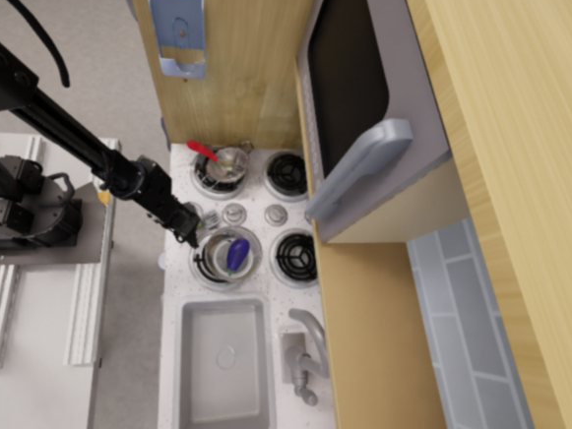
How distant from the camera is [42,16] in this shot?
4.461 ft

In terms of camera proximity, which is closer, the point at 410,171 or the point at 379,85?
the point at 410,171

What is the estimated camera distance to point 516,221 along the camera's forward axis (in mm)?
135

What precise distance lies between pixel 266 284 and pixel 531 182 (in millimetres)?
453

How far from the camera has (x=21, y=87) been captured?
0.169 metres

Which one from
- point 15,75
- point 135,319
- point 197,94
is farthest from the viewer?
point 135,319

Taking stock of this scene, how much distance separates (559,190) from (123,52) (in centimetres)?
182.4

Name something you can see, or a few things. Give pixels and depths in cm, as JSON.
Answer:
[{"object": "purple eggplant", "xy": [236, 253], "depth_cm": 48.4}, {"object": "silver cooking vessel", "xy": [233, 154], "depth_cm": 59.2}, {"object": "tap spout", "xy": [314, 323], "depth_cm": 33.8}, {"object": "microwave door", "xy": [361, 67], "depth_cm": 27.2}]

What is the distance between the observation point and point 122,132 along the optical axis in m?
1.226

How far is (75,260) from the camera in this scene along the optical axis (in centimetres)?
39.0

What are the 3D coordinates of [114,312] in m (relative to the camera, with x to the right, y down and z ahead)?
(-0.684, 0.393, 0.924)

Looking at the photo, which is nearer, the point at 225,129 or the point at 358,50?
the point at 358,50

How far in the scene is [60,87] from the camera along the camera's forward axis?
1.232 metres

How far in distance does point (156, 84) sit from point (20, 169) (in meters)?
0.251

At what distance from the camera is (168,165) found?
48.15 inches

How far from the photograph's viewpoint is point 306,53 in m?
0.404

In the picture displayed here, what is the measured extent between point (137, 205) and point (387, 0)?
1167mm

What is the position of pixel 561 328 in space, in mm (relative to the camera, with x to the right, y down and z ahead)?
(114, 49, 118)
